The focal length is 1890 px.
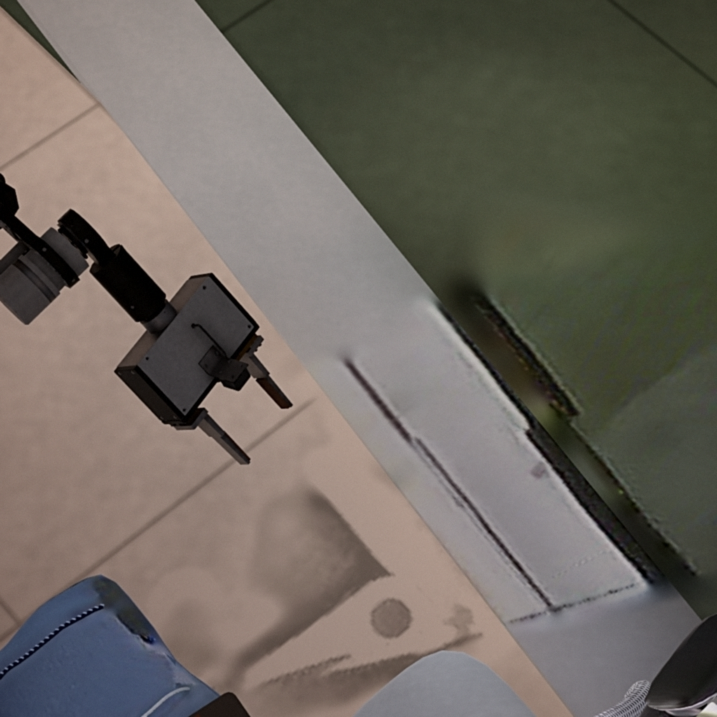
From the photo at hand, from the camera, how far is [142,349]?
6.446 feet

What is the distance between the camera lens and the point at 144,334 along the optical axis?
6.542 ft

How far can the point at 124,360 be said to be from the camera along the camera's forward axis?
1.976 m

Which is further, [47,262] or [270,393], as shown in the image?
[270,393]

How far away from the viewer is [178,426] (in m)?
1.999

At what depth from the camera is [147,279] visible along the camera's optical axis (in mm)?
1957

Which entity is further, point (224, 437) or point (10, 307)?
point (224, 437)

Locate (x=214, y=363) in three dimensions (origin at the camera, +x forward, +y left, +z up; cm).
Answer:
(199.5, 15.2, -0.5)

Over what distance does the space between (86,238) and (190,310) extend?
14.1 cm

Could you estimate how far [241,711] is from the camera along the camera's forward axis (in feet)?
5.975

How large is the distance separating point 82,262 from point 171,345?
0.426 ft

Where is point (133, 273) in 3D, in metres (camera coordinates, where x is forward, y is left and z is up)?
(1.944, 0.231, 0.087)

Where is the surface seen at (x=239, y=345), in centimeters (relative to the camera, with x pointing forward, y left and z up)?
(201.7, 12.7, 1.4)

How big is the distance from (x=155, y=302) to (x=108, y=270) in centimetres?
6.1

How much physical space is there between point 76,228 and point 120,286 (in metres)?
0.077

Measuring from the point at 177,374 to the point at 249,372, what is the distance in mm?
117

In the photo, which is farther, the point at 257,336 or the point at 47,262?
the point at 257,336

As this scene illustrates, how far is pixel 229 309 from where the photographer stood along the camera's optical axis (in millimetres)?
2012

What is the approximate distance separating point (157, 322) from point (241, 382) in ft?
0.357

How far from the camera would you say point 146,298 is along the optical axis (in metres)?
1.953

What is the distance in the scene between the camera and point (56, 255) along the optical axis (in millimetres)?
1899
